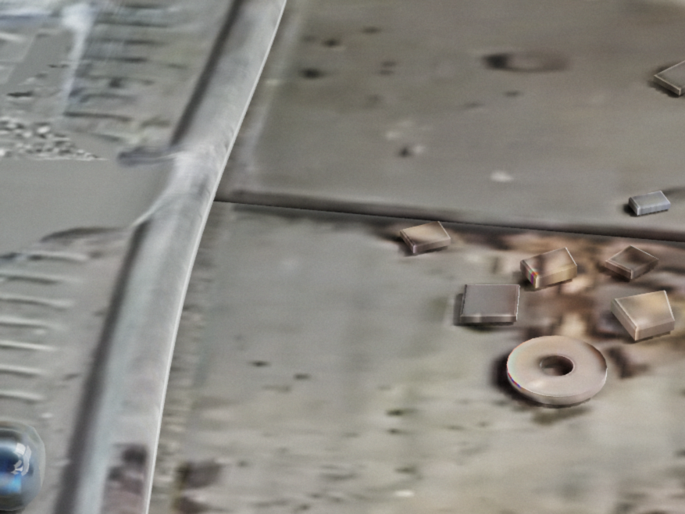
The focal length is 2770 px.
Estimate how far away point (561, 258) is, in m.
0.522
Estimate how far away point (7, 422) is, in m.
0.456
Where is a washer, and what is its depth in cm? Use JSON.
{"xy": [578, 356], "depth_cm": 49.9}
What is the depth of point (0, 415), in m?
0.478
